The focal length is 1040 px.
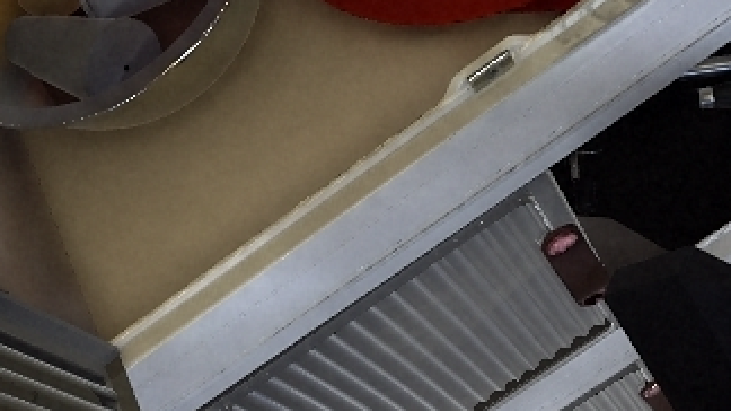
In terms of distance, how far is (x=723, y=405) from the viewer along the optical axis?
0.41 metres

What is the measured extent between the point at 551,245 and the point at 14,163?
0.28 m

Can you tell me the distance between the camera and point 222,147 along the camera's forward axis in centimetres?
49.1

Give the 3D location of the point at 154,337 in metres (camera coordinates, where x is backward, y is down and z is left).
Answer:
(-0.418, 0.053, 0.085)

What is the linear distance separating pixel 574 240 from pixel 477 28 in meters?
0.11

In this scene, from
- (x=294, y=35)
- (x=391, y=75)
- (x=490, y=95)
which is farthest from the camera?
(x=294, y=35)

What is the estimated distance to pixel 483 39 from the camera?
458 mm

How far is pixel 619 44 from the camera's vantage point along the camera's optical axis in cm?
40.5

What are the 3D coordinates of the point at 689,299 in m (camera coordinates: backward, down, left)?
(-0.393, 0.034, -0.119)

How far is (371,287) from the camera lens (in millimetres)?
454

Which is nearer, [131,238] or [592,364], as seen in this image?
[131,238]

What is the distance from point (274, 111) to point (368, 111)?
49 millimetres

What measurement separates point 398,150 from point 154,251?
14.1 centimetres

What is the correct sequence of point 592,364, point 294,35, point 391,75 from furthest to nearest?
point 592,364, point 294,35, point 391,75

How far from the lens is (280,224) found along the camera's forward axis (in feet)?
1.34

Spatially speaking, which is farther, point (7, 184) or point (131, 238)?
point (7, 184)

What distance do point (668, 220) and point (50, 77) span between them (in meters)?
0.40

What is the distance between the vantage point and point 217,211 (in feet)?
1.57

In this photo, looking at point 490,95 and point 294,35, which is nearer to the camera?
point 490,95

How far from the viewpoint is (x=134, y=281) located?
1.575 ft

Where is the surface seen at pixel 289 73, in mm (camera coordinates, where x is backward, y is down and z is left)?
(-494, -63, 36)

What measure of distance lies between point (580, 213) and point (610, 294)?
294 millimetres

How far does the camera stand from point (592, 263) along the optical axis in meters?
0.52
